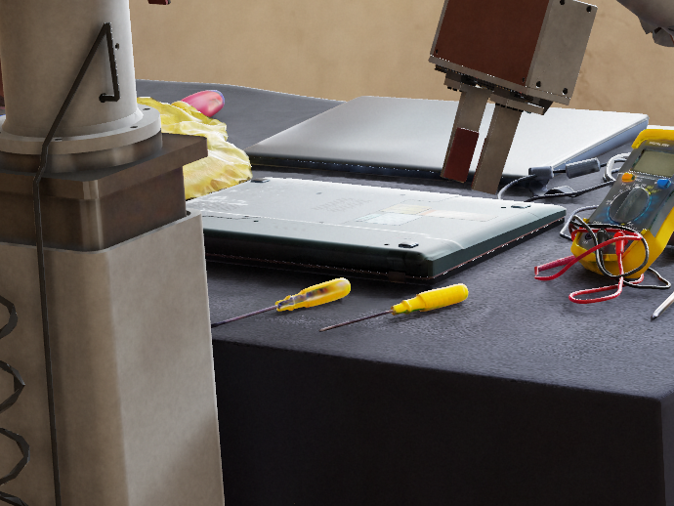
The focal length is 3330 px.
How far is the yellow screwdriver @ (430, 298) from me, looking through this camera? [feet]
About 8.9 ft.

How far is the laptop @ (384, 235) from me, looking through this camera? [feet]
About 9.4 ft.

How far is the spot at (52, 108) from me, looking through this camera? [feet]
About 8.2 ft.

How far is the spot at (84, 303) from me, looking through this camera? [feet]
About 8.2 ft.

